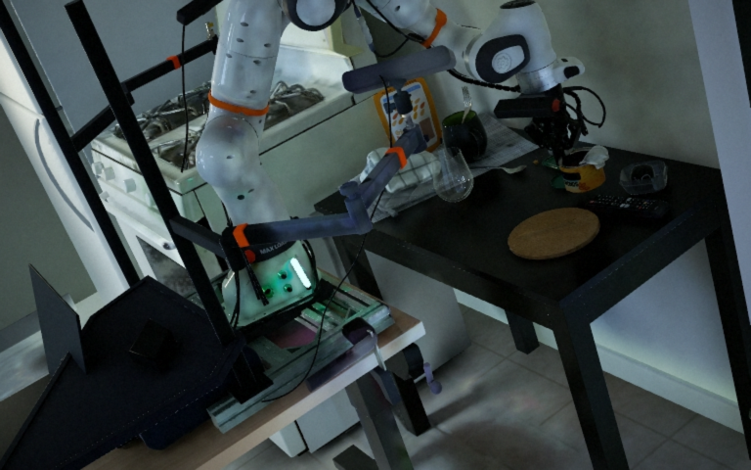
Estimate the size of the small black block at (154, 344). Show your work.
Actual span ≈ 8.5 cm
Opposite edges: (142, 366), (165, 327)
Apparent span = √((165 - 142)² + (366 - 327)²) = 45 px
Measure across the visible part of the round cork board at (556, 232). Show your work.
Actual span ≈ 18.2 cm
Opposite edges: (508, 245), (599, 222)
Apparent span = √((599 - 508)² + (245 - 222)²) = 94 px
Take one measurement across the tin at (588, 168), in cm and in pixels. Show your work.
Actual span ≈ 9.2 cm
Opposite edges: (562, 176), (605, 163)
Apparent span = √((605 - 562)² + (176 - 163)²) = 45 px
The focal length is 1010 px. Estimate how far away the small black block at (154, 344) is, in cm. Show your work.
Distance = focal length × actual span / apparent span = 1010 × 8.5 / 45 = 190.8 cm
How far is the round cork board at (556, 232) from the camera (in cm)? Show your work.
Distance = focal length × actual span / apparent span = 1010 × 18.2 / 94 = 195.6 cm
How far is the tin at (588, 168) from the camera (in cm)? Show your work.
Distance = focal length × actual span / apparent span = 1010 × 9.2 / 45 = 206.5 cm
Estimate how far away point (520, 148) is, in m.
2.42
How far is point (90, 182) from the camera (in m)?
2.14
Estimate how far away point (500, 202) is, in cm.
220.7
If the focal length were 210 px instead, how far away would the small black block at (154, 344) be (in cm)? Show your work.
Distance = focal length × actual span / apparent span = 210 × 8.5 / 45 = 39.7 cm
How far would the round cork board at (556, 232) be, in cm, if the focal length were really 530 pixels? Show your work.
Distance = focal length × actual span / apparent span = 530 × 18.2 / 94 = 102.6 cm
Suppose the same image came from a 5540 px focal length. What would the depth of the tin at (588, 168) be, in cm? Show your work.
Distance = focal length × actual span / apparent span = 5540 × 9.2 / 45 = 1132.6 cm
